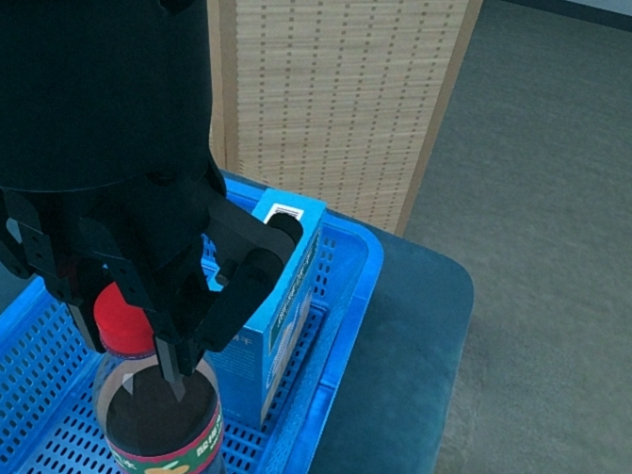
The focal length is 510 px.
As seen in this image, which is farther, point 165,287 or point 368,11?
point 368,11

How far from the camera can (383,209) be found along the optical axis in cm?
151.8

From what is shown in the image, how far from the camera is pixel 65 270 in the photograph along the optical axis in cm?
18.2

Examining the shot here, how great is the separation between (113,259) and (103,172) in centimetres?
4.8

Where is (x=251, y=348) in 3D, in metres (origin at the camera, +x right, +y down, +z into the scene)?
(-0.046, 0.079, 0.360)

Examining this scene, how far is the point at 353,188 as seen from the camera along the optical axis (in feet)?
4.67

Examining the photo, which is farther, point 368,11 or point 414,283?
point 368,11

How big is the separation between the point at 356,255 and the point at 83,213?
365mm

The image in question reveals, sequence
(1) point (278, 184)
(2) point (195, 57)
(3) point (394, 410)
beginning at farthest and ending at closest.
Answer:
(1) point (278, 184)
(3) point (394, 410)
(2) point (195, 57)

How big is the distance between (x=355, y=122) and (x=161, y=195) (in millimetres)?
1157

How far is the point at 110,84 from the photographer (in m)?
0.10

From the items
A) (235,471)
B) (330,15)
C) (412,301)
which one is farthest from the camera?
(330,15)

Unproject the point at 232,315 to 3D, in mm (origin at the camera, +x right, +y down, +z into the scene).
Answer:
(-27, 25, 164)

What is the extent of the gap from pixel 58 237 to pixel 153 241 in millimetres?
38

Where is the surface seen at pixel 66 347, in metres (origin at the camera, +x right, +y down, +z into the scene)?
(-0.224, 0.099, 0.450)

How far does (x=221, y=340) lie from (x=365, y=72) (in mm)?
1068

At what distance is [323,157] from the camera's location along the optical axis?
1.32m

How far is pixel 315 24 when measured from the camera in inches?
41.17

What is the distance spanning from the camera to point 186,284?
0.20m

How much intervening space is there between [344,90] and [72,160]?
112.0 cm

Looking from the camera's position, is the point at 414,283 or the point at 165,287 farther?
the point at 414,283

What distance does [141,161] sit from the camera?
0.398 ft

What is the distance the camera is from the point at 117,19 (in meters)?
0.10
